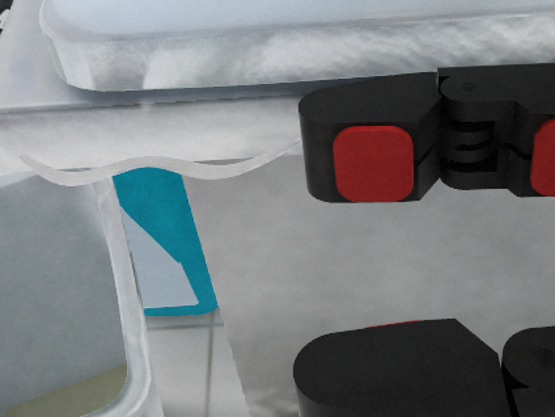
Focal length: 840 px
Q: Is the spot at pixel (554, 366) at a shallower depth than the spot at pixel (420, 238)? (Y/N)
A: Y.
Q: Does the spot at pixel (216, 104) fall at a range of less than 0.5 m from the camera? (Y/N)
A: Y.
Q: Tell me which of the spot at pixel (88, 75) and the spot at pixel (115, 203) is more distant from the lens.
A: The spot at pixel (115, 203).
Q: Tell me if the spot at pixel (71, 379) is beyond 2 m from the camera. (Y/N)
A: N.
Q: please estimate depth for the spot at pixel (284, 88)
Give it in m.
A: Roughly 0.362 m.
